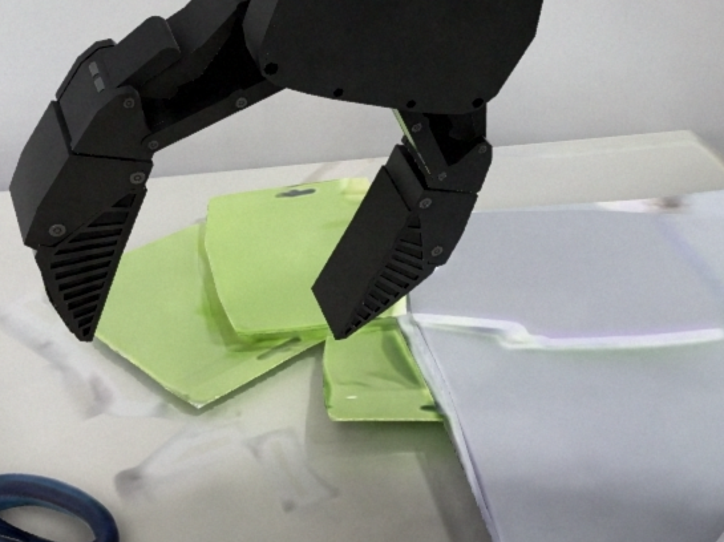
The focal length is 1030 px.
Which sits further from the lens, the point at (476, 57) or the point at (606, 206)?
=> point at (606, 206)
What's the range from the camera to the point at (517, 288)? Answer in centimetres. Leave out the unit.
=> 57.9
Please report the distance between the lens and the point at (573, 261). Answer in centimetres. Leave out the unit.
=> 61.2
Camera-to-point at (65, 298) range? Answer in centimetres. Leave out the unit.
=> 31.8
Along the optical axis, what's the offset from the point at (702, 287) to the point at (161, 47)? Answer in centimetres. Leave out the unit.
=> -31.9
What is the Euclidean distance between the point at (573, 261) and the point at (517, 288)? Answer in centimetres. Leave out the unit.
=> 5.3
